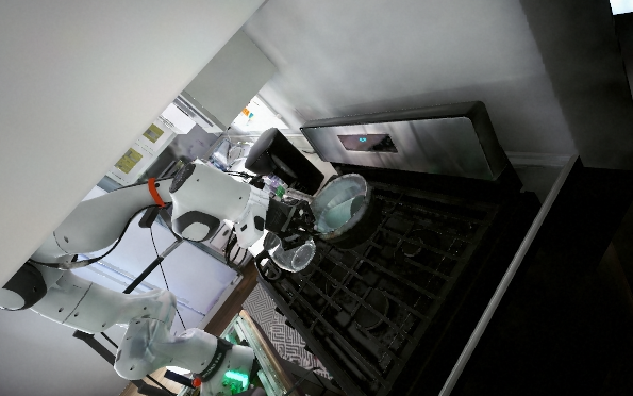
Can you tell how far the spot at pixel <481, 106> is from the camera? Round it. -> Close to 0.59 m.
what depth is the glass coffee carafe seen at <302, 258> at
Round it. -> About 1.03 m from the camera.
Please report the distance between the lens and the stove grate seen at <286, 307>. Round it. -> 1.00 m.
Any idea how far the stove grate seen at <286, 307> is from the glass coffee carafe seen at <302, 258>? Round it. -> Around 0.16 m, point to point.
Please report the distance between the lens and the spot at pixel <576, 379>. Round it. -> Approximately 0.85 m.
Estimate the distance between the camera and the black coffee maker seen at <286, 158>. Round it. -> It's roughly 1.33 m from the lens.
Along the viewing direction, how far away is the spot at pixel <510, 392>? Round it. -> That's 0.52 m.
